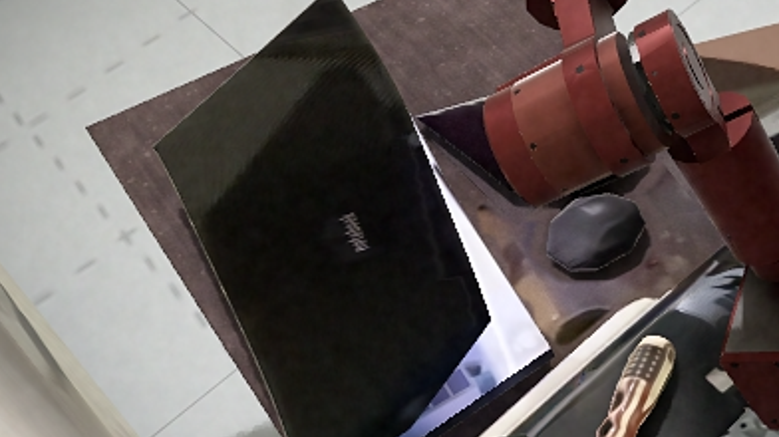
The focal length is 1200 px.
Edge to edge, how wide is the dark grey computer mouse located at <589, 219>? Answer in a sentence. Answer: The physical width of the dark grey computer mouse located at <589, 219> comes out to 9.6 cm.
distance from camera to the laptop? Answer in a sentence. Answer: Seen from the camera, the laptop lies at a depth of 102.0 cm.
